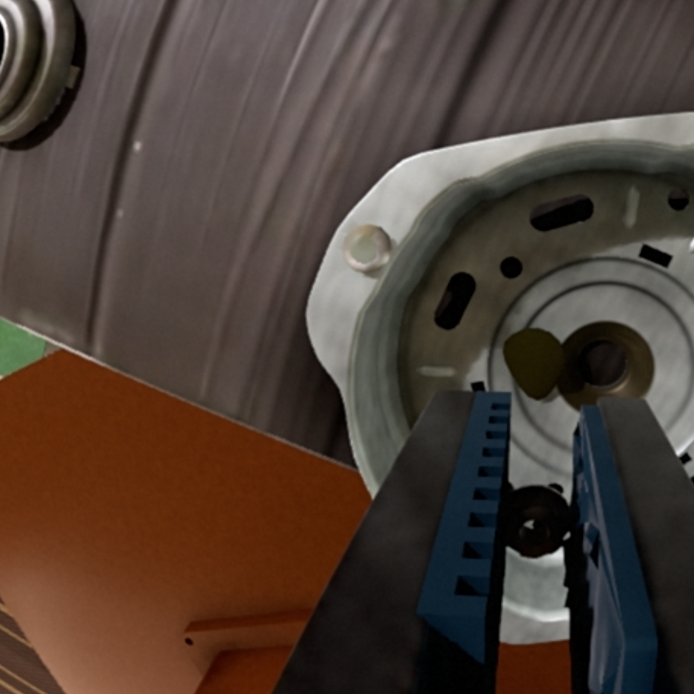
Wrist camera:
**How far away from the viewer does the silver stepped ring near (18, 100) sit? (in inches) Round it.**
Approximately 5 in.

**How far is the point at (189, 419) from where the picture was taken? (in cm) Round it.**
Somewhere near 33 cm.

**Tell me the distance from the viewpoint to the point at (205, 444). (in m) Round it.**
The depth is 0.33 m.

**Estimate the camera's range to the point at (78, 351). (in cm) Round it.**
Roughly 15 cm.

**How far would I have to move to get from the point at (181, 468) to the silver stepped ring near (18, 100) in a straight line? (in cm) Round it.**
That's roughly 25 cm.

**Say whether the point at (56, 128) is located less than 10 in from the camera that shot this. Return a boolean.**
true

